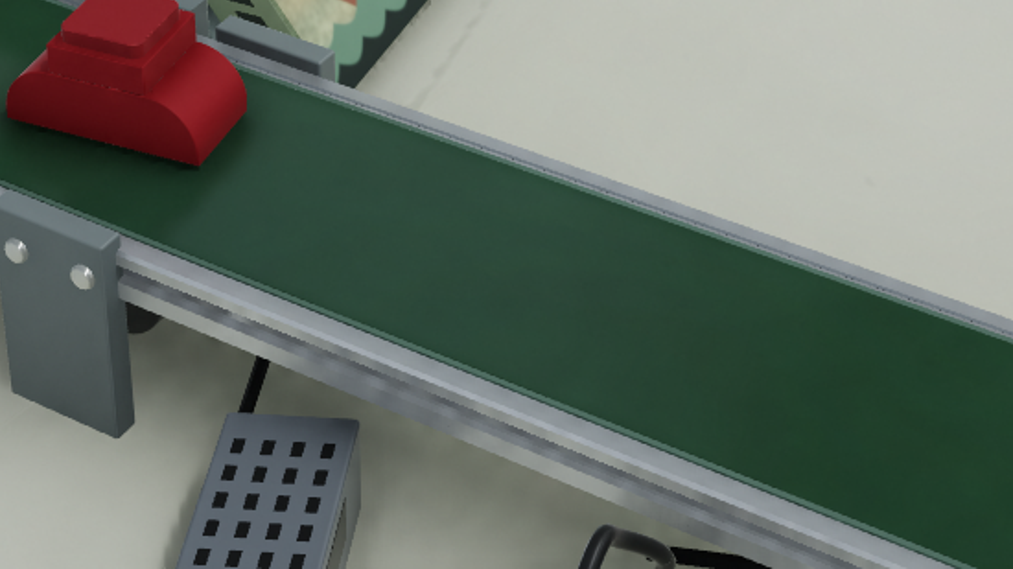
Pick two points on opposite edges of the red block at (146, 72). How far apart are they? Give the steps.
Real size: about 5.9 cm
Endpoints: (46, 47), (246, 98)
Size in the image = sqrt((246 - 46)^2 + (98 - 47)^2) = 206 px
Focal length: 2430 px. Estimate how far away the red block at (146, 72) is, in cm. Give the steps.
Distance from the camera = focal length * real size / size in the image = 2430 * 5.9 / 206 = 69.6 cm
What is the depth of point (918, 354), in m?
0.614
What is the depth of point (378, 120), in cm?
69.8
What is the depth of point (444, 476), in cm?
66.5
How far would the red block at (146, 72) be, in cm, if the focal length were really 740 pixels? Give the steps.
Distance from the camera = focal length * real size / size in the image = 740 * 5.9 / 206 = 21.2 cm
